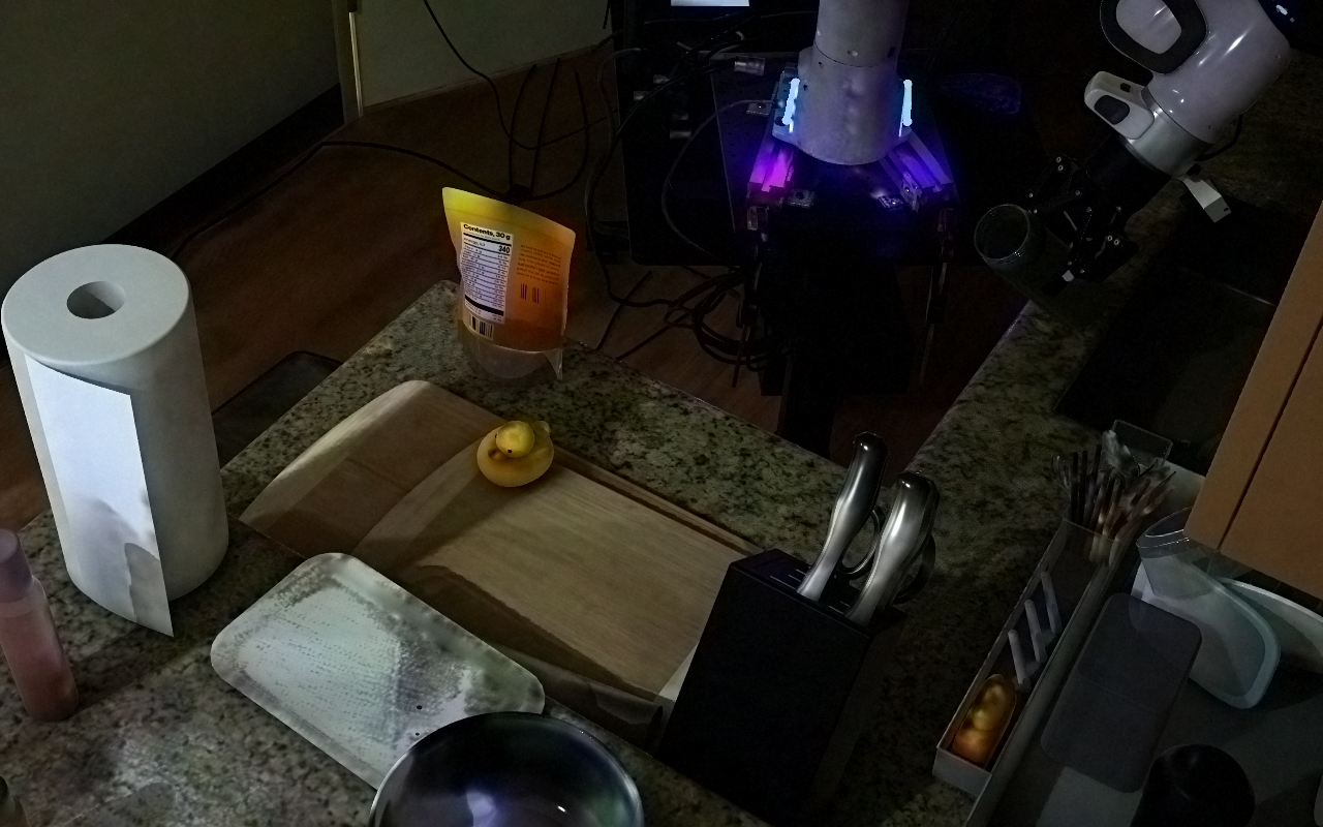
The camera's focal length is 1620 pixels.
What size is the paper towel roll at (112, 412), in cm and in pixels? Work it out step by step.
Actual size: about 31.2 cm
Endpoints: (86, 246), (147, 627)
Size in pixels = sqrt((147 - 86)^2 + (627 - 246)^2) = 386 px
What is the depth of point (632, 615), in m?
1.462
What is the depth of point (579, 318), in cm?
308.5
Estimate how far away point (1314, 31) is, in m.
2.302
